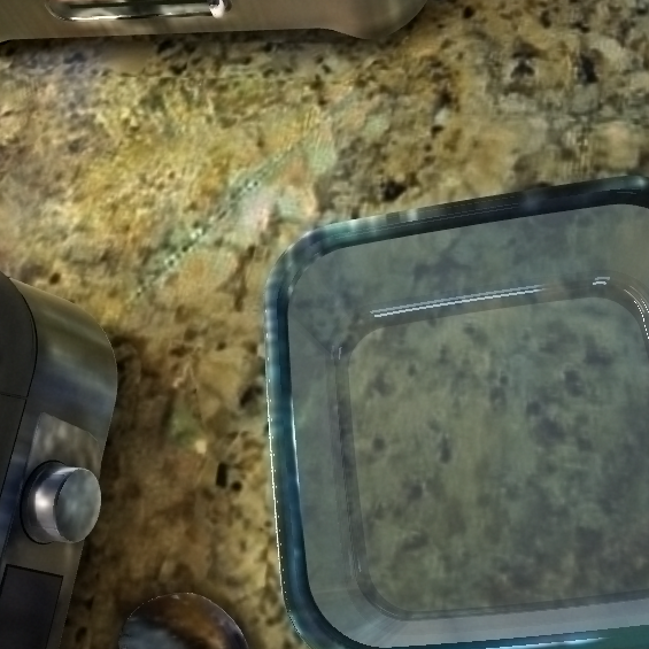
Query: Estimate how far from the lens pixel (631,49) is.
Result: approx. 16.8 in
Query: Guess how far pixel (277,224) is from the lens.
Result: approx. 16.9 in
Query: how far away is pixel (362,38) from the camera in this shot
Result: approx. 17.3 in
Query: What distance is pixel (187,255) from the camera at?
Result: approx. 17.0 in
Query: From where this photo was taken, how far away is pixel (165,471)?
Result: approx. 15.6 in
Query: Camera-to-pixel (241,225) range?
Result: approx. 17.0 in
